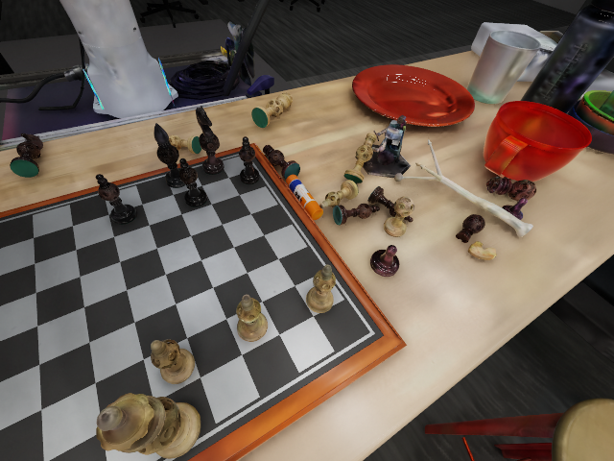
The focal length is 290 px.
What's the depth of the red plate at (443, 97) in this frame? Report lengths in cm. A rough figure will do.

About 65 cm.

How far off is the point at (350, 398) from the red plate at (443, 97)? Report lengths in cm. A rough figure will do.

About 65 cm.

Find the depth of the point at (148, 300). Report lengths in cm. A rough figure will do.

About 30 cm.

